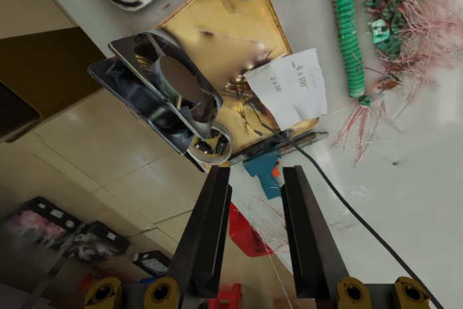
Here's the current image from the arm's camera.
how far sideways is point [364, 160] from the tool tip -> 24.4 centimeters to the right.
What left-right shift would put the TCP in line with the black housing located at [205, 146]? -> That's 8.9 centimeters to the left.
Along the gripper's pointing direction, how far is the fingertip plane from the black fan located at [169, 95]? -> Approx. 12.0 centimeters.
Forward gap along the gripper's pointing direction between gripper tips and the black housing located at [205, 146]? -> It's 21.2 centimeters.
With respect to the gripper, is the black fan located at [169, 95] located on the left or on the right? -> Hmm, left.
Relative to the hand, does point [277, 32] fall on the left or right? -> I'd say right.
